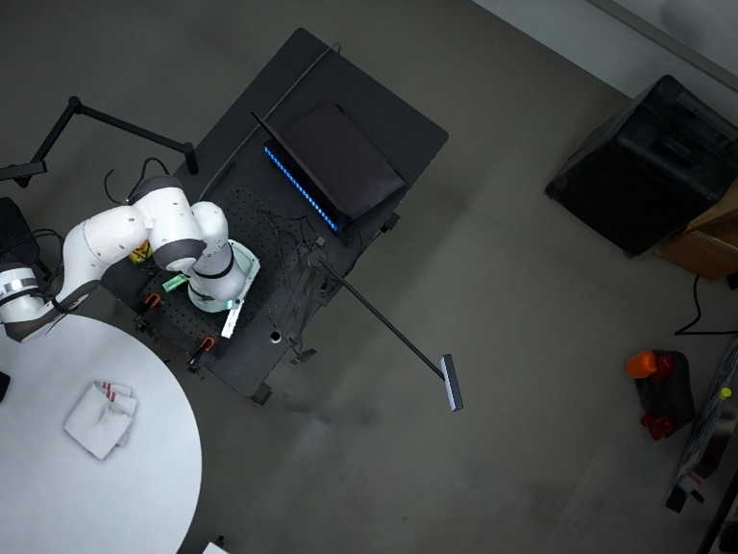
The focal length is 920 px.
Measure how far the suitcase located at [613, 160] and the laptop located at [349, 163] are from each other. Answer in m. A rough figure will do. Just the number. 1.0
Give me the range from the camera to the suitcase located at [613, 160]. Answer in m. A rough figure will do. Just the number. 3.2
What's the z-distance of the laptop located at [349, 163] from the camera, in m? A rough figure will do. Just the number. 2.8
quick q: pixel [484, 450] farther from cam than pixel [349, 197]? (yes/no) Yes
